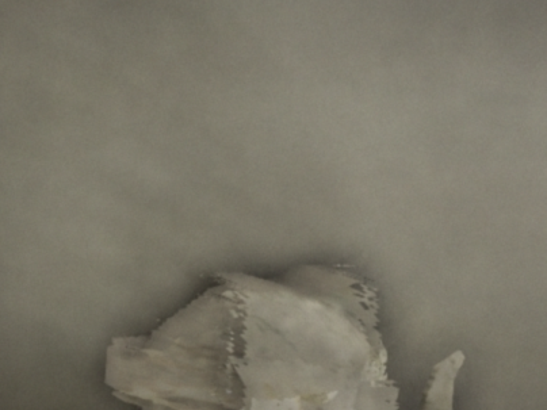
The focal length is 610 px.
What distance separates pixel (152, 260) from the white scraps at (209, 393)? No need to be exact.
=> 0.03 metres
Please tell me the depth of the white scraps at (209, 393) as seen from the camera. No need to be exact.
=> 0.11 metres
Report the depth value at pixel (469, 299). No need to be exact.
=> 0.12 metres
What's the depth of pixel (152, 260) in this frame? No need to be exact.
=> 0.12 metres
For this image, determine the depth of pixel (202, 275). No need to be exact.
=> 0.12 metres
What's the distance from my viewpoint to pixel (92, 129)? No need to be exact.
=> 0.12 metres
how far away is pixel (309, 18) from the camera in this shot
No need to be exact.
=> 0.11 metres
